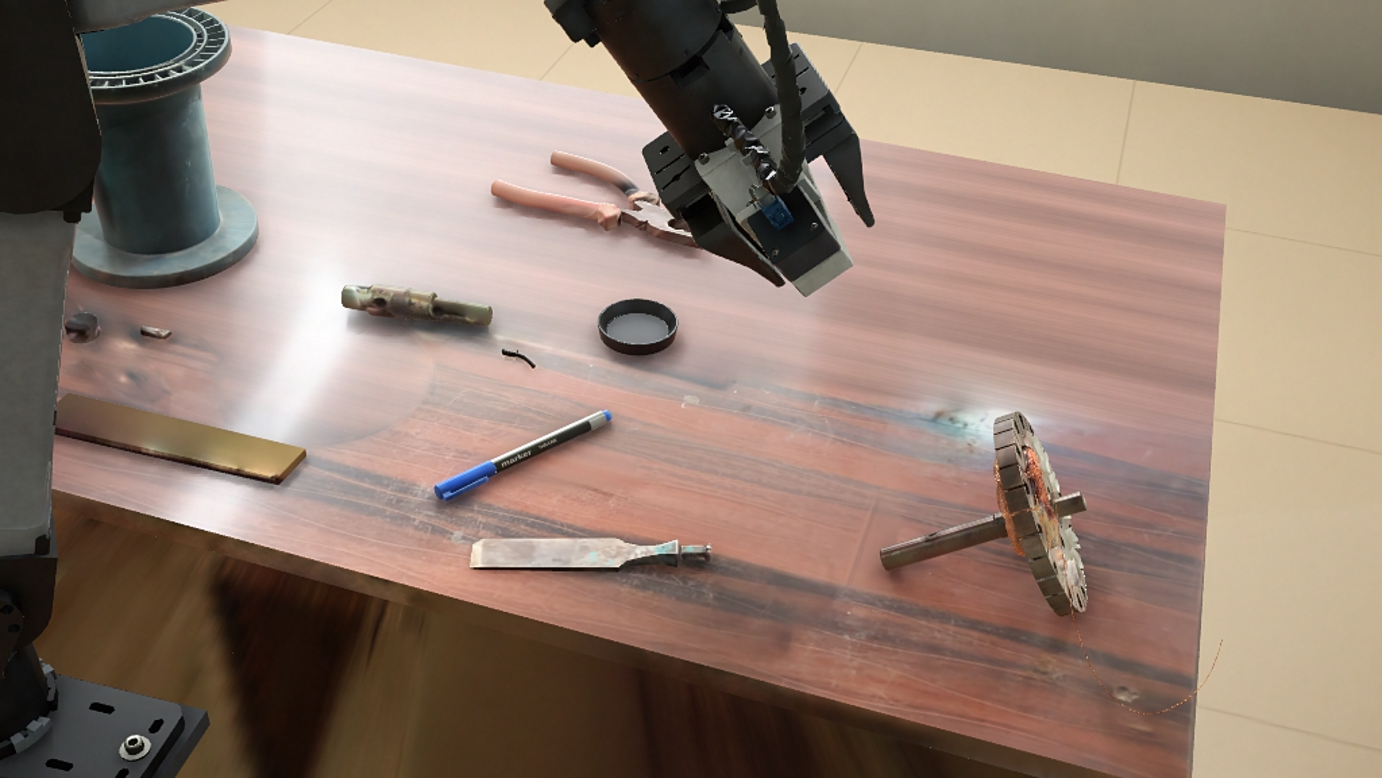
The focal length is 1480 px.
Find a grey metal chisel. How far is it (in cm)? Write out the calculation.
Location: (524, 553)
Opposite edges: (471, 555), (677, 555)
Apparent size = 677 − 471 = 206 px
Actual size ≈ 13.1 cm
Depth = focal length × actual size / apparent size = 1480 × 13.1 / 206 = 94.1 cm
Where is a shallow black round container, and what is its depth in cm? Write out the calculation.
Location: (652, 335)
Opposite edges: (598, 326), (677, 326)
Apparent size = 677 − 598 = 79 px
Actual size ≈ 6.0 cm
Depth = focal length × actual size / apparent size = 1480 × 6.0 / 79 = 112.4 cm
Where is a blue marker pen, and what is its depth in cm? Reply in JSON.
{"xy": [599, 416], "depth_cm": 104.4}
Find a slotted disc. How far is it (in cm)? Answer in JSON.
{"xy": [1027, 477], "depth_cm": 86.7}
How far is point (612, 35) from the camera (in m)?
0.69
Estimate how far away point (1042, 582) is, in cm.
85.5
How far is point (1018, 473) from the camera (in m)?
0.85
